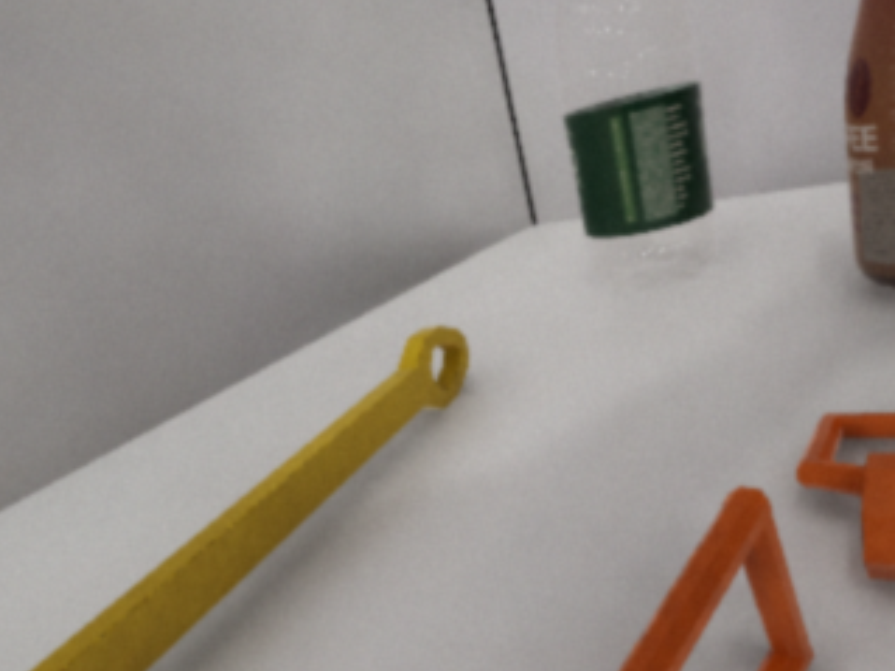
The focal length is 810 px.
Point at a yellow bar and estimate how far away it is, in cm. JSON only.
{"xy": [96, 661], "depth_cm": 16.4}
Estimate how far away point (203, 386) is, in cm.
40.8
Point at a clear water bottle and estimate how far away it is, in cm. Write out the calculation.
Pixel: (646, 161)
Edge pixels: (556, 72), (695, 55)
Size in the image = √((695 - 556)² + (72 - 55)²) = 140 px
True size ≈ 5.7 cm
Depth = focal length · true size / size in the image = 810 · 5.7 / 140 = 33.0 cm
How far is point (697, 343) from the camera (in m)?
0.296
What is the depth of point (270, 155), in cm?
42.8
